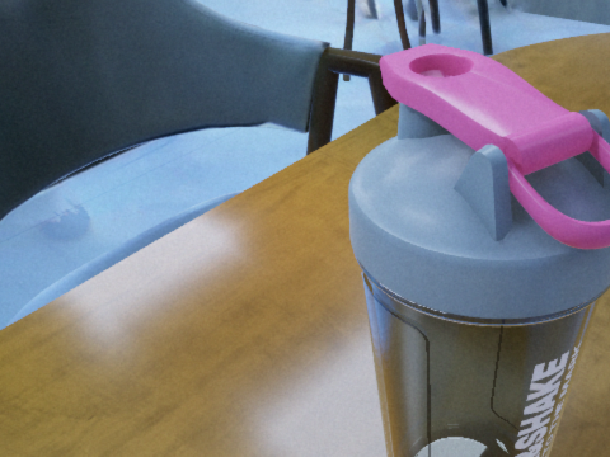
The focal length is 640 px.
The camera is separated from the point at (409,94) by twenty centimetres.
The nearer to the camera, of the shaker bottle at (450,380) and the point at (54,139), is the shaker bottle at (450,380).
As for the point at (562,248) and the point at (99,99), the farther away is the point at (99,99).
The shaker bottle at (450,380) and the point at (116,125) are sixty-seven centimetres apart.
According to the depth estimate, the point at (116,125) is seventy-nine centimetres from the camera.
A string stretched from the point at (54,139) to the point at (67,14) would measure fourteen centimetres.
